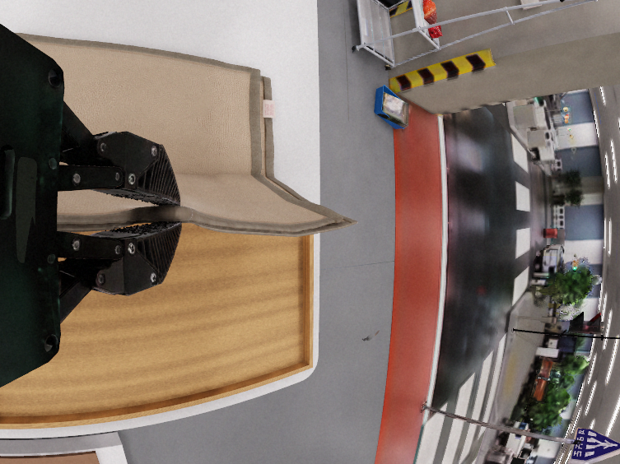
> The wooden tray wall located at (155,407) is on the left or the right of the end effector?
Left.
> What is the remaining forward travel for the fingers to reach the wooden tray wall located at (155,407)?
About 13 cm.
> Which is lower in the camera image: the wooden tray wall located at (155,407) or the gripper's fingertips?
The wooden tray wall located at (155,407).
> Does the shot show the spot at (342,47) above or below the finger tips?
Above.
